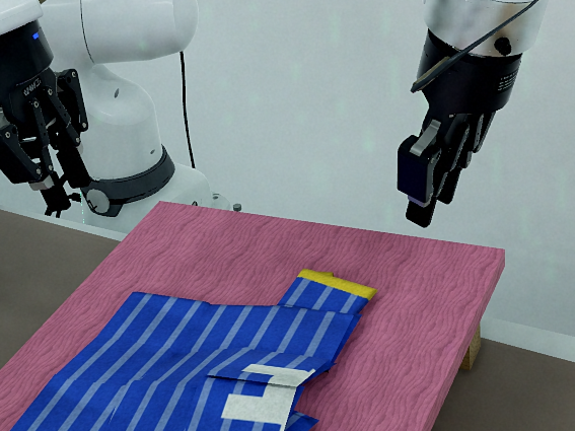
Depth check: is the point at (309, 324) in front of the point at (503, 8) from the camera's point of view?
no
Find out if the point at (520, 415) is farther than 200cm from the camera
no
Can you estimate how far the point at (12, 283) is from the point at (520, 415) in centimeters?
61.2
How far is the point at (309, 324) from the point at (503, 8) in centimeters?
34.6
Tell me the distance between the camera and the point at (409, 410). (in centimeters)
95.8
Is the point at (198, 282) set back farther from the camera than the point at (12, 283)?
no
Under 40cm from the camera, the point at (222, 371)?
no
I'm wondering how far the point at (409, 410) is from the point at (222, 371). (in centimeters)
15.5
